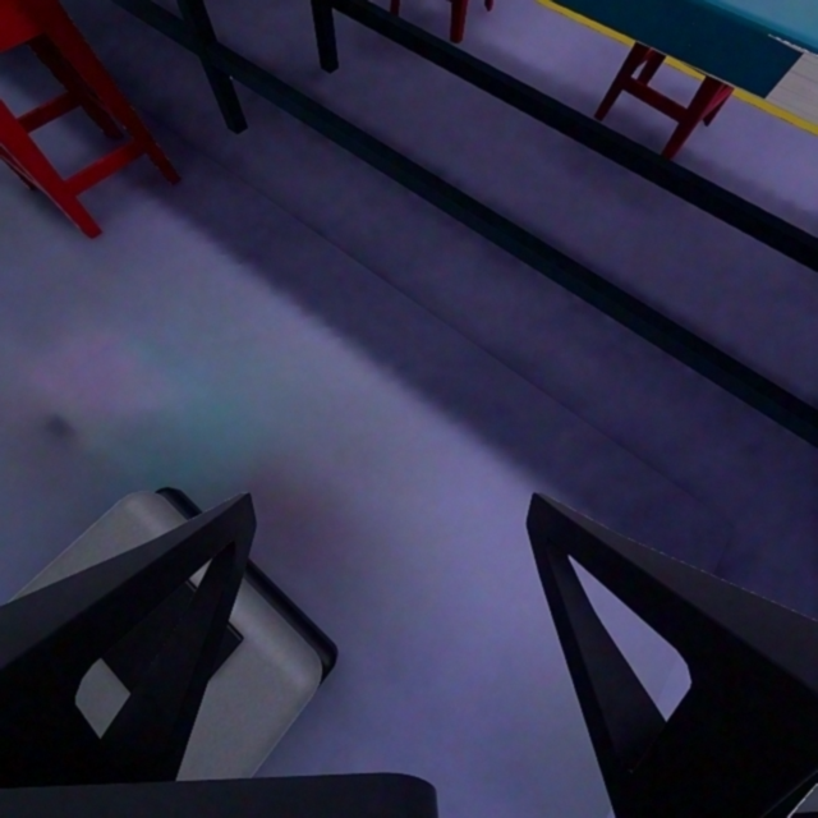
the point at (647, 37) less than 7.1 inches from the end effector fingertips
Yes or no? no
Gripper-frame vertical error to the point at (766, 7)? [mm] up 193 millimeters
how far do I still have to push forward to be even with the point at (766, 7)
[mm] 172 millimeters
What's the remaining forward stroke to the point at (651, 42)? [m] 0.199 meters
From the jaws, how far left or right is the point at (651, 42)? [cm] right 16.3 centimeters
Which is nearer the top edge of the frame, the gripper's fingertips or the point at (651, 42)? the point at (651, 42)
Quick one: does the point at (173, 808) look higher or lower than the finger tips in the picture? lower
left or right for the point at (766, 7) right
